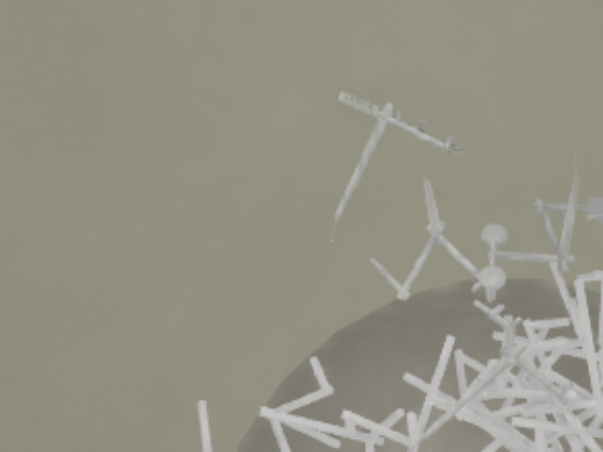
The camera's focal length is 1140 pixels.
Prompt: Could you check which is nearer to the camera, the point at (395, 162) or the point at (381, 11)?
Response: Looks like the point at (381, 11).

Prompt: Under 300 mm from the camera, the point at (488, 287)?
Response: Nope

Prompt: How far are the point at (104, 13) and the white runner located at (385, 118) from each other? In mm, please.
Response: Approximately 169 mm.

Prompt: Of the two, the white runner located at (385, 118) and the point at (275, 289), which one is farther back?
Response: It's the point at (275, 289).

Prompt: Could you check which is nearer to the camera, the point at (104, 13) or the point at (58, 339)?
Response: That would be the point at (104, 13).

Prompt: Distance of the point at (544, 73) from the lens? In mm, please.
Response: Estimated at 707 mm.

